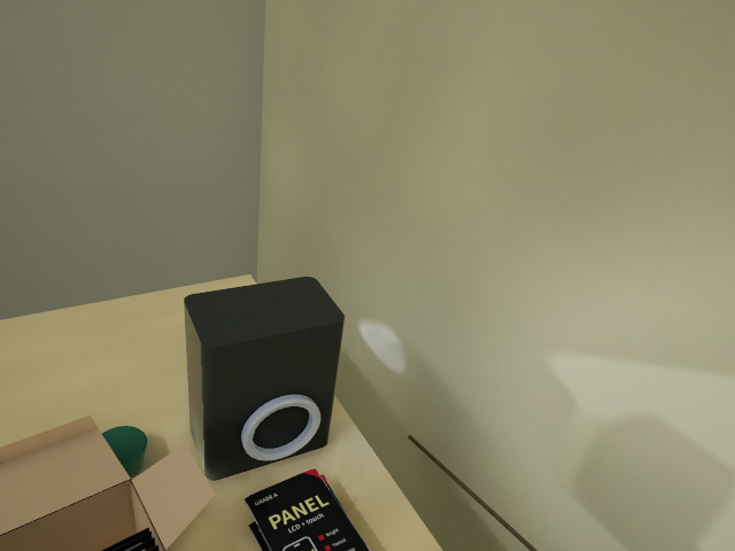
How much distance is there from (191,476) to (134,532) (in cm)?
11.7

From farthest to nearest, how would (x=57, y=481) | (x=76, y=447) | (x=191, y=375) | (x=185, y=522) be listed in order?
1. (x=191, y=375)
2. (x=76, y=447)
3. (x=57, y=481)
4. (x=185, y=522)

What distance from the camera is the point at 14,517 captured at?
1.608 feet

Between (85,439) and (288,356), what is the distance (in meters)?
0.225

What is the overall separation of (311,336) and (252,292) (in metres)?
0.095

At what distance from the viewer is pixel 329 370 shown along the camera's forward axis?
650mm

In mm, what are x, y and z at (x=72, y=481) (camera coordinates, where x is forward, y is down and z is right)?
(529, 196, -280)

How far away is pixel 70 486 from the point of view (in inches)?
20.63

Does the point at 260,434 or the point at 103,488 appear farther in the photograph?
the point at 260,434

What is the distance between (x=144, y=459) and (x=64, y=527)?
145mm

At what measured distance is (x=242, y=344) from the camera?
57.0cm

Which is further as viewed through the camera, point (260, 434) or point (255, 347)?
point (260, 434)

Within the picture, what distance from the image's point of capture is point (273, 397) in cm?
63.1

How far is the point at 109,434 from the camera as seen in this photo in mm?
654

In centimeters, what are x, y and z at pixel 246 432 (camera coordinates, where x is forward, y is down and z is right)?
(62.6, 17.6, -13.6)

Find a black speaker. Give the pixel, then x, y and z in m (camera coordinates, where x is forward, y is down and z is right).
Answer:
(236,398), at (0.604, 0.134, -0.143)

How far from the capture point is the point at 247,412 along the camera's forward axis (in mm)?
623

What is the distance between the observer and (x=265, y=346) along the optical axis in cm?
58.5
